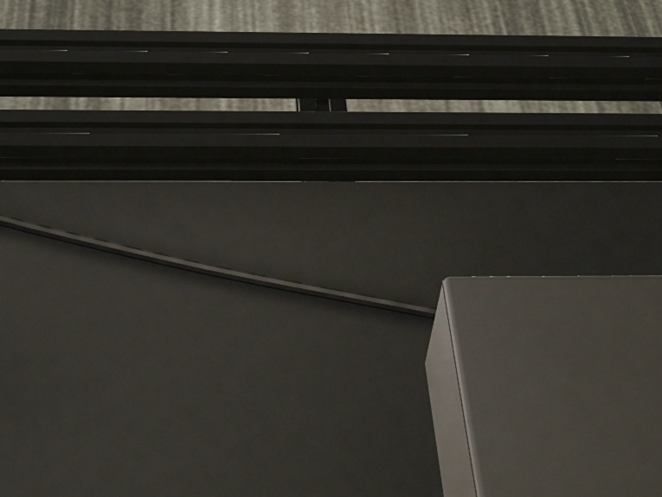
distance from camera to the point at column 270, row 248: 77 cm
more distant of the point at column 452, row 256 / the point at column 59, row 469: the point at column 452, row 256
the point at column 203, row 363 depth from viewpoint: 71 cm
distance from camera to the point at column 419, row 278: 76 cm
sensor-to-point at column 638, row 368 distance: 65 cm
